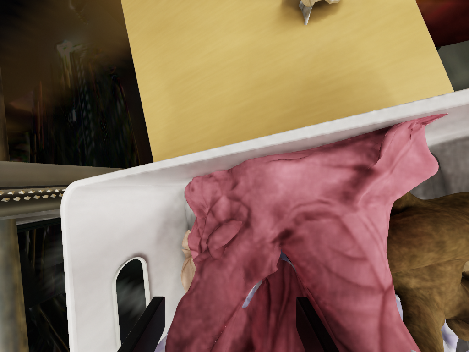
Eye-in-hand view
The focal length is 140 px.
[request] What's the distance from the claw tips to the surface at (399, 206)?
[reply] 15 cm
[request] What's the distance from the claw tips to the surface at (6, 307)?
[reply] 25 cm
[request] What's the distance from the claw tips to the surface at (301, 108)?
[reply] 25 cm
